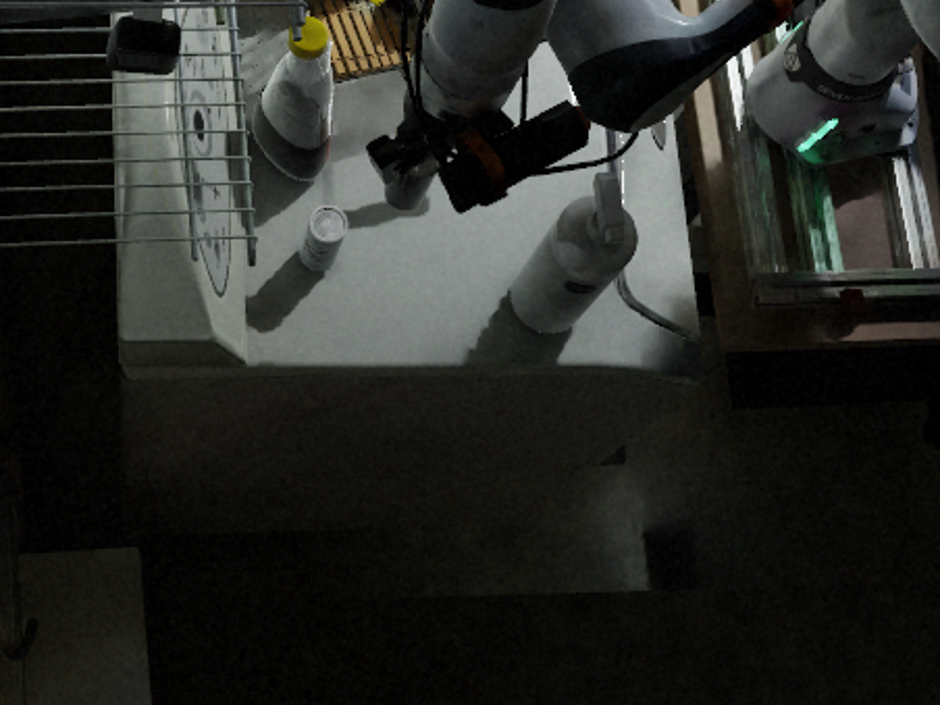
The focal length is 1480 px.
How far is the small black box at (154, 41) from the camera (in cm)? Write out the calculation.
Actual size ≈ 4.8 cm
Edge pixels: (108, 41), (180, 41)
Size in pixels = 180 - 108 = 72 px
Depth = focal length * actual size / size in pixels = 1480 * 4.8 / 72 = 98.7 cm
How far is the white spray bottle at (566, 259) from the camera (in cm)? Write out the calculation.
Actual size ≈ 8.4 cm
Edge pixels: (541, 239), (605, 290)
Size in pixels = sqrt((605 - 541)^2 + (290 - 239)^2) = 82 px
Depth = focal length * actual size / size in pixels = 1480 * 8.4 / 82 = 151.6 cm
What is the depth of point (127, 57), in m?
0.953
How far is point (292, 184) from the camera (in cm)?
165.4
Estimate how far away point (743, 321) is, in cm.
184.4
